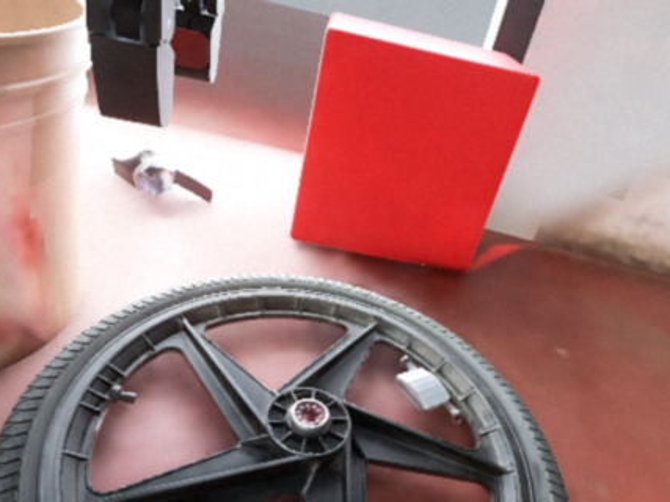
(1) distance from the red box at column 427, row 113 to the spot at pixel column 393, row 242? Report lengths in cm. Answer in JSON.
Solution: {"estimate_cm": 21.5}
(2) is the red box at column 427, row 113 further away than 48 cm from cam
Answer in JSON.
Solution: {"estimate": true}
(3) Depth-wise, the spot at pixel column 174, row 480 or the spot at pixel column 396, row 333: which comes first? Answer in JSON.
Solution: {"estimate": "spot at pixel column 174, row 480"}
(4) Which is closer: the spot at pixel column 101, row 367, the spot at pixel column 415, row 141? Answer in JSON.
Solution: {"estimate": "spot at pixel column 101, row 367"}
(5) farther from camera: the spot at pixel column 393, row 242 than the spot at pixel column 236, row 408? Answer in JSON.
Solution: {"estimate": true}
